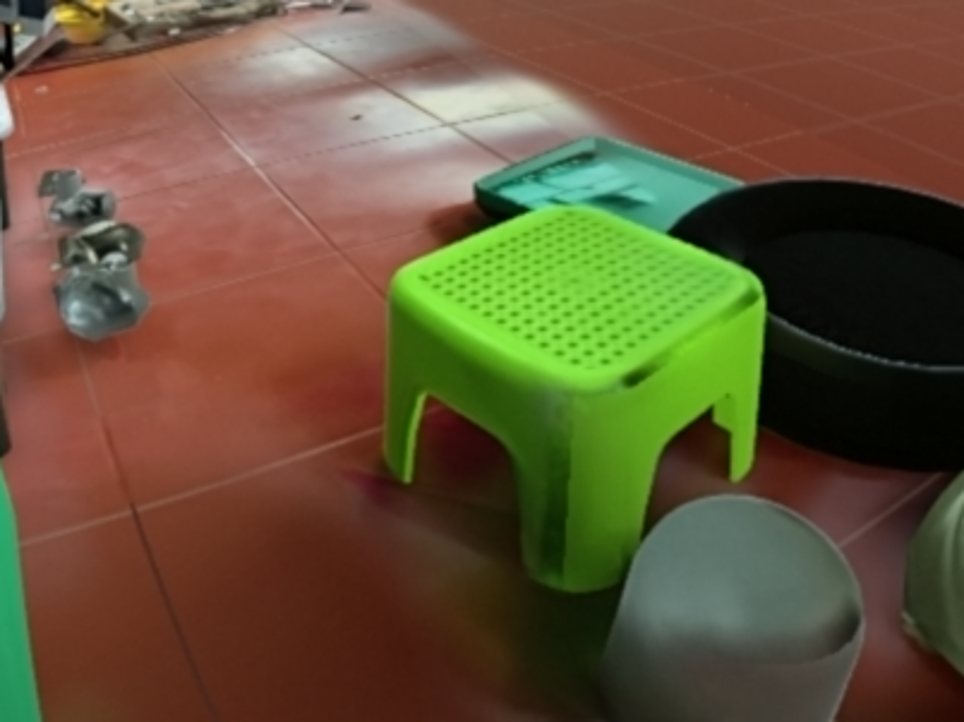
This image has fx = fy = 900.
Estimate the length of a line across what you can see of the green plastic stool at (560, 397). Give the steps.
Actual size ~ 26.3 cm
Edges: (386, 384), (755, 412)
Apparent size = sqrt((755 - 386)**2 + (412 - 384)**2) = 370 px
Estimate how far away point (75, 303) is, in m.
0.767
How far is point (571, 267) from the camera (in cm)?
62.7
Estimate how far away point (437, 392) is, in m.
0.585
